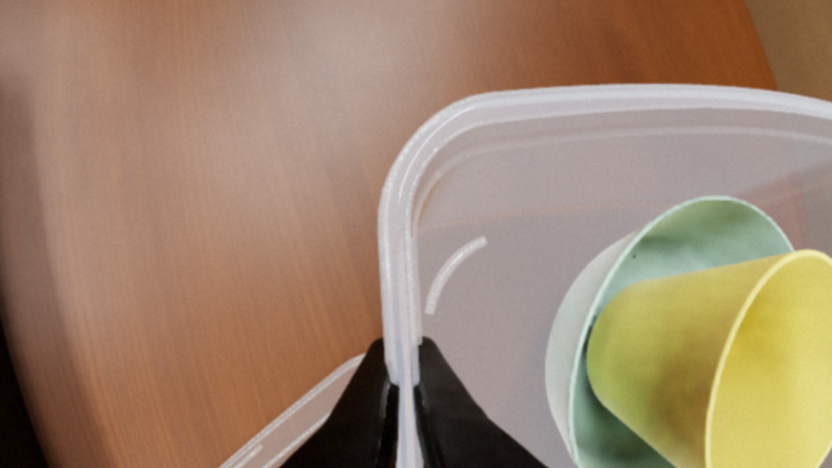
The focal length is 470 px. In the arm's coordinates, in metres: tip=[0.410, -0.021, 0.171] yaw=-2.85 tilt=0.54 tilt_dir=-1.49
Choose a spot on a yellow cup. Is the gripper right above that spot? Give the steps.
Yellow cup: at (778, 390)
Spot straight below the gripper: (374, 313)
Offset right in the picture ≈ 0.135 m
Offset up in the picture ≈ -0.040 m
Picture right, in the arm's axes = (cos(yaw), sin(yaw)) = (cos(-2.85), sin(-2.85)) = (-0.958, -0.287)
Picture up, in the arm's axes = (-sin(yaw), cos(yaw)) = (0.287, -0.958)
Move = offset right × picture right + offset up × picture up = 0.135 × (-0.958, -0.287) + (-0.040) × (0.287, -0.958) = (-0.141, 0.000) m
New position = tip + move = (0.410, -0.021) + (-0.141, 0.000) = (0.269, -0.021) m
Length of the move = √((-0.141)² + 0.000²) = 0.141 m
Lined up (within 0.02 m)? 0.141 ≥ 0.02, so no
